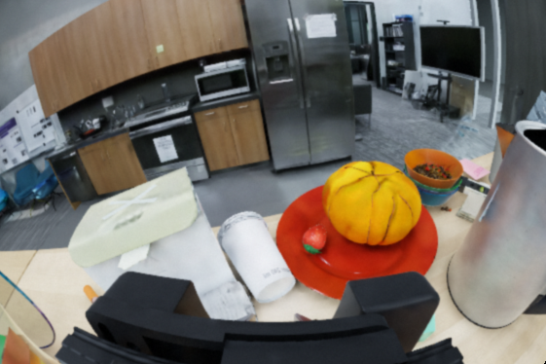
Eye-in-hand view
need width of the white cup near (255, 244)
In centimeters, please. 6
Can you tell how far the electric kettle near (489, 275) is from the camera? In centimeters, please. 15
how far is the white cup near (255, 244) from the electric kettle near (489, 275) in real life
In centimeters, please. 29
